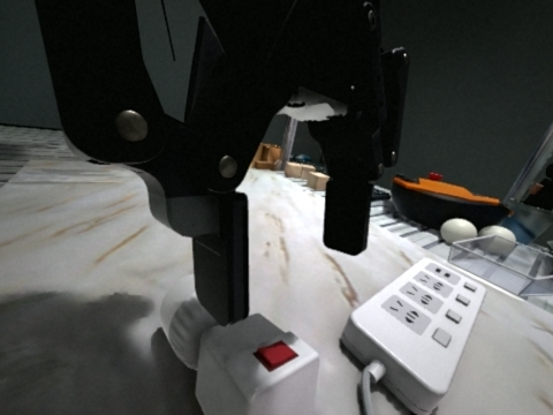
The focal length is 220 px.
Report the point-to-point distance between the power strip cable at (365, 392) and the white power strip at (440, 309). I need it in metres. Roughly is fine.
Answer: 0.12
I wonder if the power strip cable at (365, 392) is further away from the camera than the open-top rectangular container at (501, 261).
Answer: No
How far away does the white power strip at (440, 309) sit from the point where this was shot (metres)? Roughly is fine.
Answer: 0.22
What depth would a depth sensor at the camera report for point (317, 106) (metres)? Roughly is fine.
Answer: 0.08
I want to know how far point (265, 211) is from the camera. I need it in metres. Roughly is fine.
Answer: 0.43
